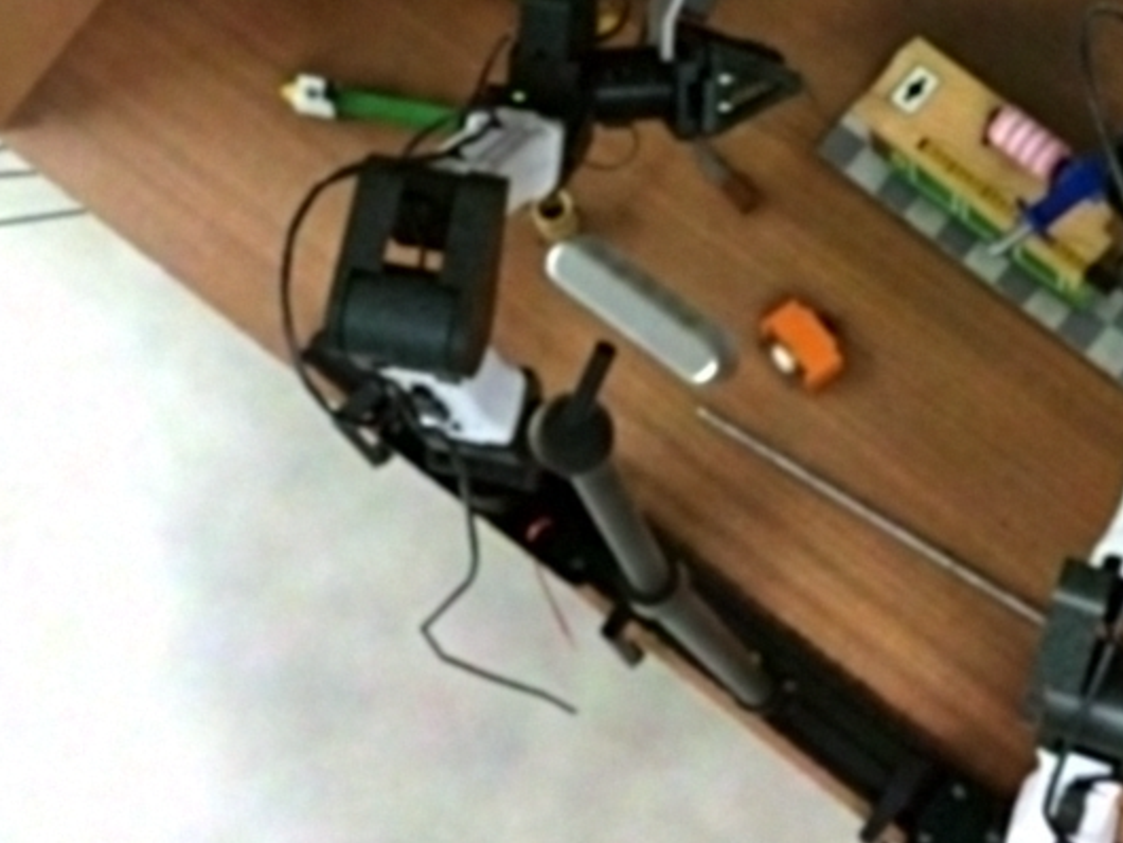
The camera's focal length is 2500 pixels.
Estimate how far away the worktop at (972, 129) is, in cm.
198.0
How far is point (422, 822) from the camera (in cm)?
254.5
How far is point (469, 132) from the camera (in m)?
1.66
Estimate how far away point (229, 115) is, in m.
2.06
